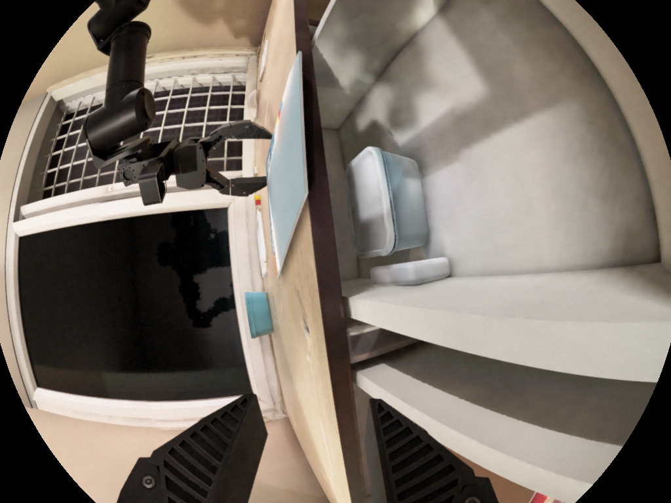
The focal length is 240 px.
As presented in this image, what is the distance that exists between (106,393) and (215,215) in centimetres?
81.0

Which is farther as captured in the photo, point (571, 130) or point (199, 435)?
point (571, 130)

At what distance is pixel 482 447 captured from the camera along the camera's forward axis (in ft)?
0.258

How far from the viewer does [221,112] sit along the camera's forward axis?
0.999 m

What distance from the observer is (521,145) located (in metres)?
0.157

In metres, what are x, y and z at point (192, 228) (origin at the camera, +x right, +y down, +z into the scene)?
(-0.469, -0.077, 0.691)

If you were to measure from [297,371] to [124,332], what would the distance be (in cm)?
67.5

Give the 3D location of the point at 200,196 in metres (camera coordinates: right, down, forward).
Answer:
(-0.442, -0.182, 0.688)

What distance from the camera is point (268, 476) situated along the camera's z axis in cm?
39.4

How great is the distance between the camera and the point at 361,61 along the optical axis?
0.300 meters

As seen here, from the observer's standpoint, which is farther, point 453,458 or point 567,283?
point 567,283

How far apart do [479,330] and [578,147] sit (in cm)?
17.4

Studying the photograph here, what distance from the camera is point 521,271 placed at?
0.177m

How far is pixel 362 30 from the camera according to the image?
233mm

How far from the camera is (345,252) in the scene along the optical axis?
0.480m

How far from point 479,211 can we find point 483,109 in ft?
0.364

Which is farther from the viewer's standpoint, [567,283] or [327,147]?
[327,147]
